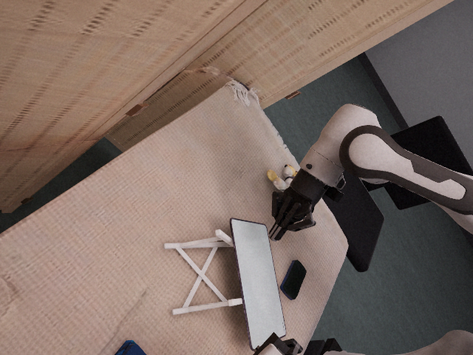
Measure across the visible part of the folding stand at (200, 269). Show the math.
Physical size ≈ 14.9 cm
Edge pixels: (196, 240), (206, 308)
Apparent size = sqrt((206 - 196)^2 + (308 - 240)^2) = 69 px
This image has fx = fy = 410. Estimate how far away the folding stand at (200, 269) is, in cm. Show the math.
Distance from the camera = focal length * physical size / apparent size = 410 * 14.9 / 69 = 88.5 cm
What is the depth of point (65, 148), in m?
0.992
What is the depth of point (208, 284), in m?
0.955
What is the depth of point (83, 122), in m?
0.877
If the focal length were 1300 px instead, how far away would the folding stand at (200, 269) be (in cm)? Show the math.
Distance from the camera = focal length * physical size / apparent size = 1300 * 14.9 / 69 = 280.7 cm
